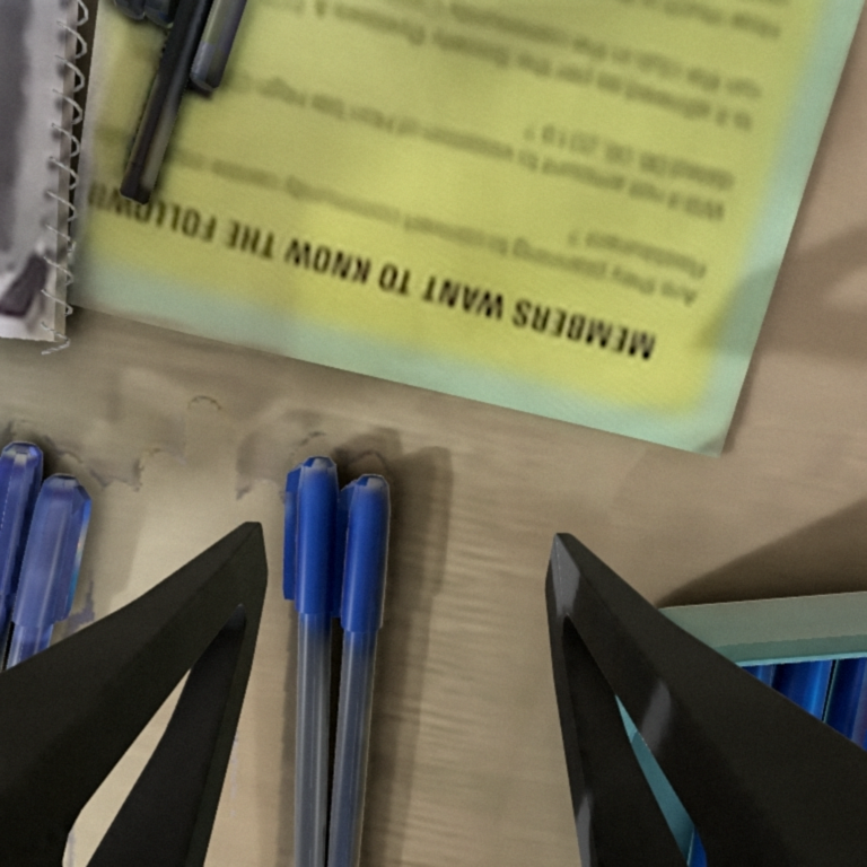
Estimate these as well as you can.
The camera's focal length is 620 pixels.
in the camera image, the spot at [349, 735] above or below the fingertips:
below
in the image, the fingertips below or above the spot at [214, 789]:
above
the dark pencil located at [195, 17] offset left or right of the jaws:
left by 56 mm
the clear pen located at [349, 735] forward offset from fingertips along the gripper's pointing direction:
14 mm
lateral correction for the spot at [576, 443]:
right
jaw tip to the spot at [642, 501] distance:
85 mm
